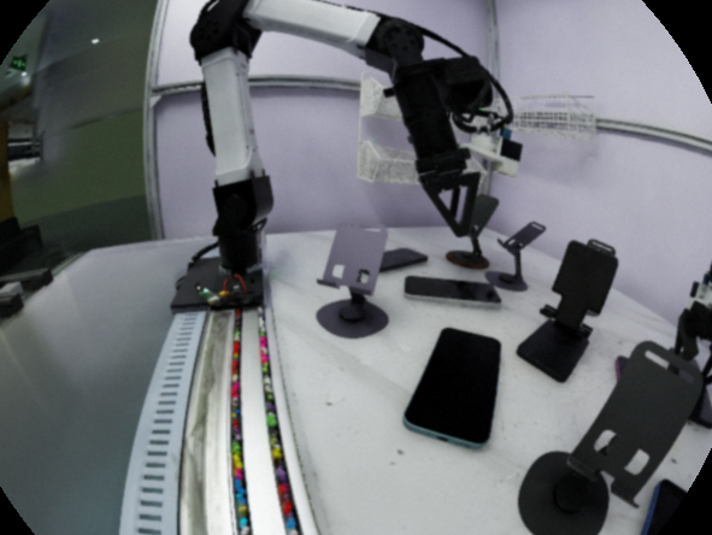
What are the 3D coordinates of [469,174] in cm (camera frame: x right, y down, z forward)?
(12.1, -10.0, 27.1)

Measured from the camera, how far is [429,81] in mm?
279

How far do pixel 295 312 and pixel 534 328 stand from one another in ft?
1.04

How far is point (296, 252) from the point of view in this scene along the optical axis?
54.3 centimetres

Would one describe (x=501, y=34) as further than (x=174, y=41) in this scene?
Yes

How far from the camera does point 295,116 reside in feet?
2.04

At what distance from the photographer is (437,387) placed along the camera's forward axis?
0.22 m

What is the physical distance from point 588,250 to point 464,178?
0.558 ft

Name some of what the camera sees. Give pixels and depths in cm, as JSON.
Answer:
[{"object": "grey round phone stand", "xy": [369, 258], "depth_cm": 29.7}, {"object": "black phone stand", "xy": [582, 280], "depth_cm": 24.4}, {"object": "dark round phone stand", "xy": [565, 478], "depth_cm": 11.7}]

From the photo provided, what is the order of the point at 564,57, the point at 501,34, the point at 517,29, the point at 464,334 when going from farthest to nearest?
the point at 501,34, the point at 517,29, the point at 564,57, the point at 464,334

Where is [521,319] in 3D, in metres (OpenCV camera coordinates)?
(0.231, 0.071, 0.337)

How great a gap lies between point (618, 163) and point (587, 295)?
484 mm

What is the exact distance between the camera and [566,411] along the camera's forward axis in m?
0.18

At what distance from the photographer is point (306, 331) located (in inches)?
11.85

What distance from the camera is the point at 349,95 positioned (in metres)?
0.64

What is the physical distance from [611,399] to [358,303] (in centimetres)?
29.0

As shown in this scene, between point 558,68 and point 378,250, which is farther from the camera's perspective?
point 558,68

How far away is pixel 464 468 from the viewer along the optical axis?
150 millimetres
